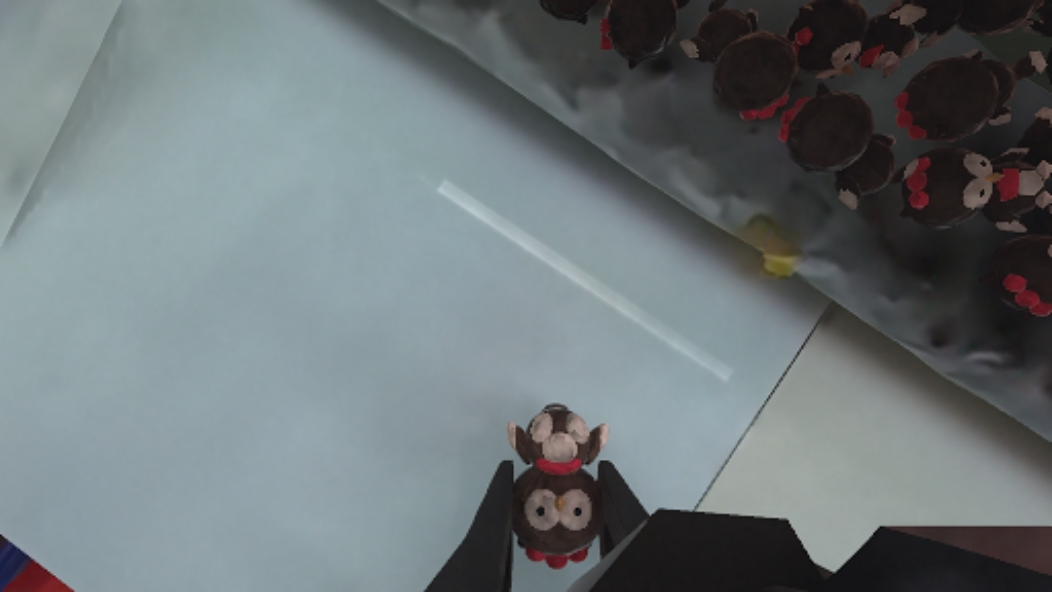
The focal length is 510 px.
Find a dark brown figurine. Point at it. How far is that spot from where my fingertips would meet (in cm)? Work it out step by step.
Where the fingertips would meet: pixel (555, 476), depth ≈ 13.6 cm
Dark brown figurine: pixel (985, 87), depth ≈ 14.0 cm
Forward = object depth - fingertip depth = 14.0 - 13.6 = 0.4 cm
Right of the fingertips ≈ 11.8 cm
Down from the fingertips ≈ -10.6 cm
Distance = sqrt(forward^2 + right^2 + down^2) = sqrt(0.4^2 + 11.8^2 + (-10.6)^2) = 15.9 cm
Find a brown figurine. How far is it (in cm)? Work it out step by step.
Position in the image: (545, 498)
Edges: (556, 403), (566, 565)
Size in pixels = sqrt((566 - 556)^2 + (565 - 403)^2) = 162 px
True size ≈ 3.8 cm
Distance from the camera = focal length * true size / size in pixels = 510 * 3.8 / 162 = 12.0 cm
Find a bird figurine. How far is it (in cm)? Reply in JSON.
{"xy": [839, 42], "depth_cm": 14.8}
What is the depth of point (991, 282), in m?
0.154
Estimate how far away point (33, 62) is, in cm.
16.6
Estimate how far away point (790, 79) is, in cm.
14.6
